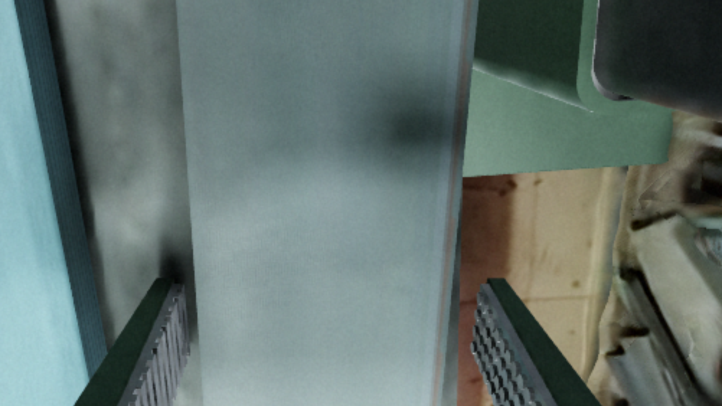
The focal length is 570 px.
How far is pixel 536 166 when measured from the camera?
2.833ft

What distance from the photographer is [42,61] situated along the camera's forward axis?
12.2cm

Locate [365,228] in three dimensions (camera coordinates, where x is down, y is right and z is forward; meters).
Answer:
(0.006, 0.000, 0.140)

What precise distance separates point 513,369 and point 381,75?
2.76 inches

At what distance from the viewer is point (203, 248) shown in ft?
0.449

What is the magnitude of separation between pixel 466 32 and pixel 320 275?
66 millimetres

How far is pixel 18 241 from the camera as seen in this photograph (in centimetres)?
12.4

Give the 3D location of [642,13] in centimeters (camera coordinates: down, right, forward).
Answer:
(-7.3, 10.7, 23.0)

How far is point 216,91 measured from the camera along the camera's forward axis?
4.92 inches

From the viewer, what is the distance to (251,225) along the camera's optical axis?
0.136 m

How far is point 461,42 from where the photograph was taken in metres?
0.128

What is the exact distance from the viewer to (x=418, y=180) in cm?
13.7

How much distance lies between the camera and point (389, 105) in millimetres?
130

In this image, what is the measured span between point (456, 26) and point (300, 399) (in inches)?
4.04

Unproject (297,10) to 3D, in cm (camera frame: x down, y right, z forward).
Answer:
(-4.1, -1.4, 12.1)
